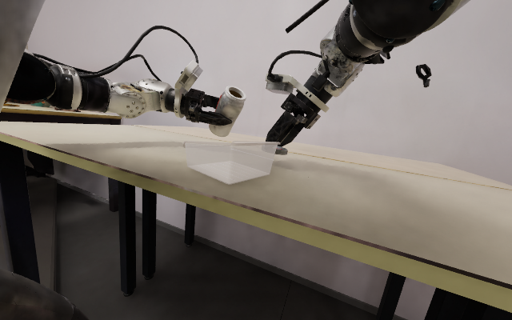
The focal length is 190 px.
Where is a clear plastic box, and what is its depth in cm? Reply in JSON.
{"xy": [244, 154], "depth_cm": 22.1}
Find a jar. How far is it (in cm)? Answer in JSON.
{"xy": [235, 105], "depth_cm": 37.7}
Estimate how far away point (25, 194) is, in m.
0.494
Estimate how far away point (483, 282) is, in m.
0.116
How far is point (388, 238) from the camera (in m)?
0.145
